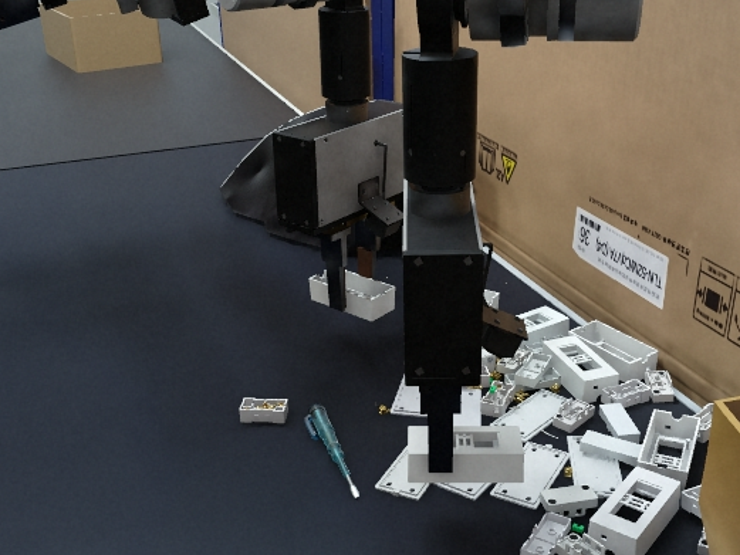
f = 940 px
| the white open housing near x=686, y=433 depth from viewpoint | 752 millimeters. |
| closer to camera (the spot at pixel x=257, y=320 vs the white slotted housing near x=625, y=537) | The white slotted housing near x=625, y=537. |
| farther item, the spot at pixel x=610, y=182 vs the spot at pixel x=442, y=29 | The spot at pixel x=610, y=182. |
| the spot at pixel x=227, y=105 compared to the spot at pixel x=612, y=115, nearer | The spot at pixel x=612, y=115. |
